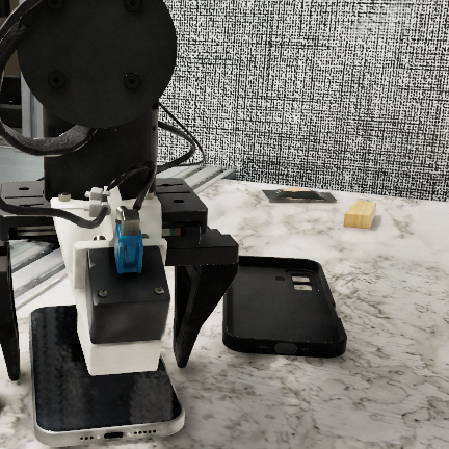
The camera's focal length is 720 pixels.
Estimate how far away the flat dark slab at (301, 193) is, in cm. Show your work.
True span ≈ 8.1 cm
Endpoints: (263, 192), (332, 194)
Span in the image = √((332 - 263)² + (194 - 192)²) = 69 px
Distance = focal length · true span / span in the image = 720 · 8.1 / 69 = 84.5 cm
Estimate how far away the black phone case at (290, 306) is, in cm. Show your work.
True span ≈ 7.7 cm
Endpoints: (222, 303), (335, 309)
Span in the image = √((335 - 222)² + (309 - 303)²) = 113 px
Distance = focal length · true span / span in the image = 720 · 7.7 / 113 = 49.1 cm
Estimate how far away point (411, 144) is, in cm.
89.7
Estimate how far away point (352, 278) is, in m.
0.565
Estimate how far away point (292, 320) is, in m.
0.473
